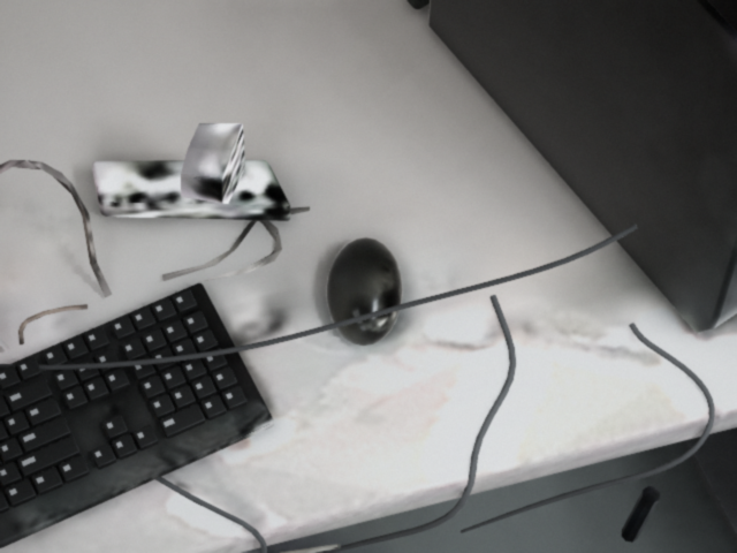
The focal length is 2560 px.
distance from camera to the surface at (492,54) (cm)? Number only.

222

Distance between the surface at (263,411) and the surface at (580,135) please
(in cm) Number only.

35

Say whether the surface at (685,209) is located less than 450 centimeters from the camera that shot this. Return a boolean.

true

Camera distance of the surface at (88,402) (cm)? Number only.

212

How much distance separates the camera from the surface at (675,241) (cm)? Number only.

211

The surface at (580,135) is less than 400 centimeters from camera, true? Return a boolean.

true

